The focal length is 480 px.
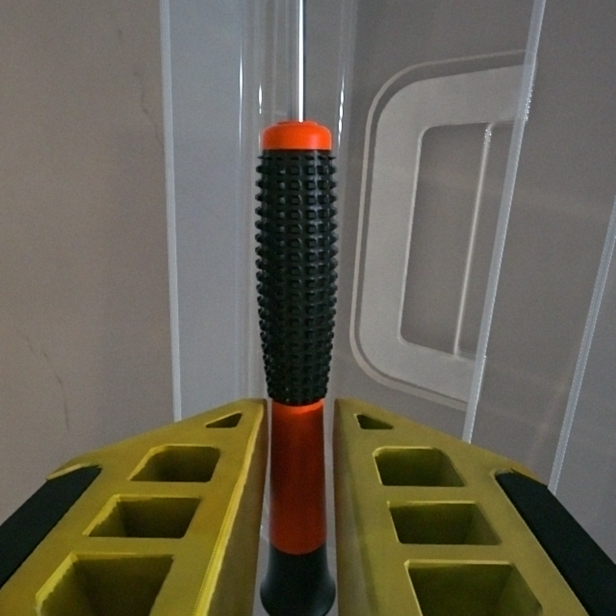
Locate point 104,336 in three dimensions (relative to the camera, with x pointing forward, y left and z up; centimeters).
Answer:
(29.7, 12.6, -1.8)

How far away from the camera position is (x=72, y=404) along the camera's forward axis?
32.4 centimetres

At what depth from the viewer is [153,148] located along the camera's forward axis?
249mm

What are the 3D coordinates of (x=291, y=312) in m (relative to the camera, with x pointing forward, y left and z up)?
(0.078, 0.003, -0.001)

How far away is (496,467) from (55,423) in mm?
343

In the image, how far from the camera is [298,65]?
2.82 inches

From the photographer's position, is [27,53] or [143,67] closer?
[143,67]

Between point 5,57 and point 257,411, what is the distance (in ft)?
0.96

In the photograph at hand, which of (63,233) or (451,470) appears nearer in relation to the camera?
(451,470)

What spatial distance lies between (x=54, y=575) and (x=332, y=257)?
56 millimetres

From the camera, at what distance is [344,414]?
83 millimetres

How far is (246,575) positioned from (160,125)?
0.23 metres

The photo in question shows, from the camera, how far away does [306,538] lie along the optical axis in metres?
0.09

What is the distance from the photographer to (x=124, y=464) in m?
0.07

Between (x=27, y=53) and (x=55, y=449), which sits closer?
(x=27, y=53)

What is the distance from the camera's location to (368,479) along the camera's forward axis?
6.3cm

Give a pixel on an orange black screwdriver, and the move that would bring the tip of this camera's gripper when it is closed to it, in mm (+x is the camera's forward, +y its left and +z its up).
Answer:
(298,574), offset (-4, 0, -31)

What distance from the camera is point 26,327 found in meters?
0.32
